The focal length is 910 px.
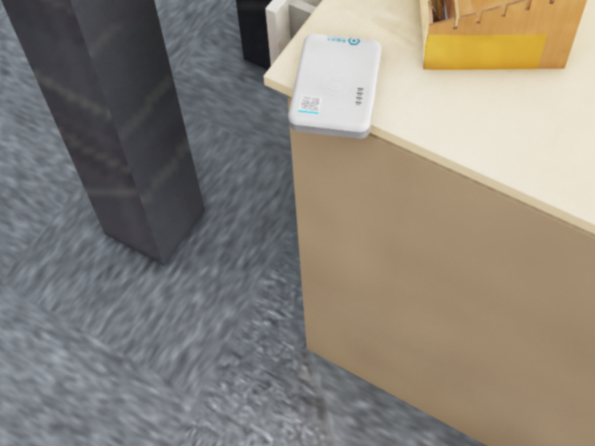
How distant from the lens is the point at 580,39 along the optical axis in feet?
3.349

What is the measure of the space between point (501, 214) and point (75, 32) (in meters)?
0.597

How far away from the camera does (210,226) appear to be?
177.5 cm

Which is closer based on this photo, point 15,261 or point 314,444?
point 314,444

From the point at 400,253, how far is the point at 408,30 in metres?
0.286

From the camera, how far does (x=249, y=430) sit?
1.572m

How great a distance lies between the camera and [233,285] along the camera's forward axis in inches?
67.35

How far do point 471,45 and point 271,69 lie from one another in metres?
0.221

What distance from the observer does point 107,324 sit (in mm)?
1681

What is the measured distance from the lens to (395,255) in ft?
3.842

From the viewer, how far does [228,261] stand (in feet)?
5.696

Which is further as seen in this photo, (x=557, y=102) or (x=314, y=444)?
(x=314, y=444)

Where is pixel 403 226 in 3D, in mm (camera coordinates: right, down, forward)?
(128, 4, 1101)

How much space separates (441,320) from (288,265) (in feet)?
1.722

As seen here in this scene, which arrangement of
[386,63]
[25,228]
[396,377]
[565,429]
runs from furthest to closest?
1. [25,228]
2. [396,377]
3. [565,429]
4. [386,63]

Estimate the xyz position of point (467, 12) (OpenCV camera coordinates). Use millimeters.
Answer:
(187, -232, 998)

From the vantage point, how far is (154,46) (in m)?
1.347
